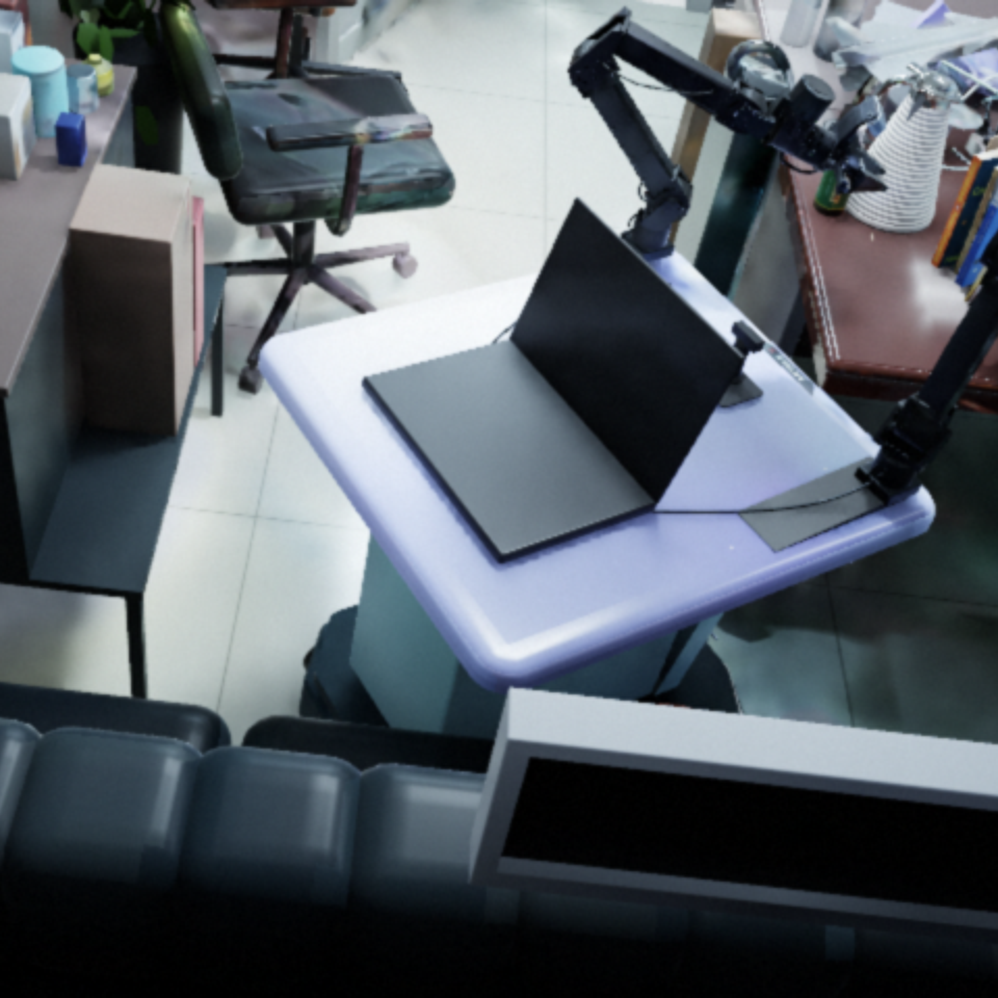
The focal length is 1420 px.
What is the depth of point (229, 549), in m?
2.851
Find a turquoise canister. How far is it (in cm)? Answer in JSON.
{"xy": [36, 67], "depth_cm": 228.4}
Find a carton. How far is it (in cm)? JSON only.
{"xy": [129, 246], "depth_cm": 219.7}
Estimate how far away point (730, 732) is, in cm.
105.6
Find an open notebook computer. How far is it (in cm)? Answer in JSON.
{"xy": [574, 356], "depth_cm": 203.6}
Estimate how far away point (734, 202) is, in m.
2.591
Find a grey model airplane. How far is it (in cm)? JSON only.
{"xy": [882, 61], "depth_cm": 258.6}
